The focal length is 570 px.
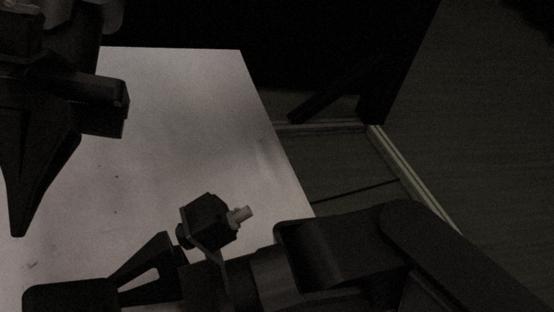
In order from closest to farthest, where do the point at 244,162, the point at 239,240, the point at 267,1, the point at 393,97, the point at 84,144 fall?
the point at 239,240 → the point at 84,144 → the point at 244,162 → the point at 267,1 → the point at 393,97

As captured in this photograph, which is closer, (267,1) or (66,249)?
(66,249)

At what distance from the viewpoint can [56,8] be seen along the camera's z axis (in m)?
0.337

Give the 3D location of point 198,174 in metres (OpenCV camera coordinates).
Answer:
(-0.081, 0.019, 0.586)

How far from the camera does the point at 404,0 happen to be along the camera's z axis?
1672 mm

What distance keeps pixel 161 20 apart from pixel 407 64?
2.500ft

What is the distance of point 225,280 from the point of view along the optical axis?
362mm

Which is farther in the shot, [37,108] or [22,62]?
[37,108]

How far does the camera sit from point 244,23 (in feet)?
5.754

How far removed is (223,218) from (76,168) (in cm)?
26.7

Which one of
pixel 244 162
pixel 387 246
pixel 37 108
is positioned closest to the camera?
pixel 37 108

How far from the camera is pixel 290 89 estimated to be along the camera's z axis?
1972mm

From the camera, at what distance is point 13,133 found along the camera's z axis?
12.91 inches

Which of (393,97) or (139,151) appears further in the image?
(393,97)

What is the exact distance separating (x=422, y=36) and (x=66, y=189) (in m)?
1.394

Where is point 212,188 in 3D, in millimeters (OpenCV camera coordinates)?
(-65, 33, 576)

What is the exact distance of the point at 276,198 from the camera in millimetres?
589

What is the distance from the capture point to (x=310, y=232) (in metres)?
0.417

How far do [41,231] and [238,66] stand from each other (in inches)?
14.01

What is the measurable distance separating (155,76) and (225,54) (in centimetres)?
11.4

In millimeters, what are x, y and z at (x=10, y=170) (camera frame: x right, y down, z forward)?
(-157, 9, 333)

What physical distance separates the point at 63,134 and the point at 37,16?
0.086 meters

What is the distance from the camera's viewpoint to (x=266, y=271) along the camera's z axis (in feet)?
1.263
